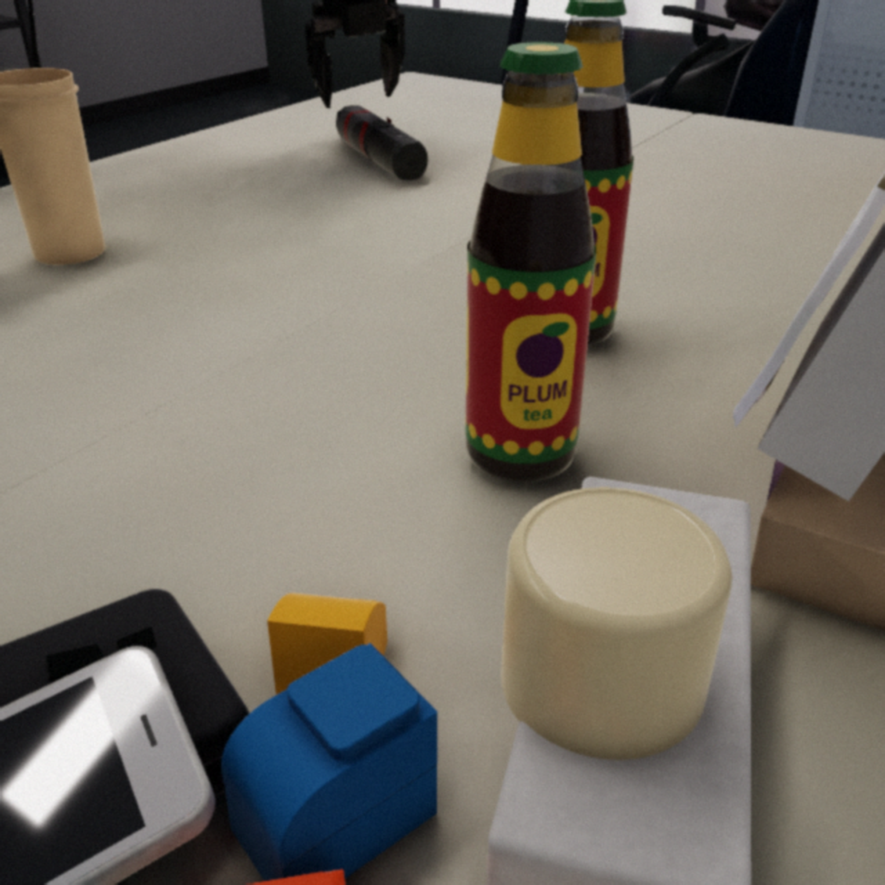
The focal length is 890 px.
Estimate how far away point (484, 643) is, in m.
0.319
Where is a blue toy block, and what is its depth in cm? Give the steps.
Pixel: (371, 772)
Endpoints: (236, 838), (428, 702)
Span in the image = √((428 − 236)² + (838 − 702)²) = 235 px
True span ≈ 6.6 cm
Distance from the camera = focal length × true span / span in the image = 890 × 6.6 / 235 = 25.0 cm
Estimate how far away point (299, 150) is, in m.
0.857
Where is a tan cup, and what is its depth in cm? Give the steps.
Pixel: (49, 140)
Endpoints: (31, 69), (64, 263)
Span in the image = √((64 − 31)² + (263 − 69)²) = 197 px
True span ≈ 12.8 cm
Distance from the camera = focal length × true span / span in the image = 890 × 12.8 / 197 = 57.8 cm
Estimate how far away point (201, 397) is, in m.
0.465
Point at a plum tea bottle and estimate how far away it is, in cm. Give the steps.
Pixel: (528, 226)
Endpoints: (526, 482), (536, 43)
Span in the image = √((536 − 526)² + (482 − 43)²) = 439 px
True span ≈ 17.6 cm
Distance from the camera = focal length × true span / span in the image = 890 × 17.6 / 439 = 35.7 cm
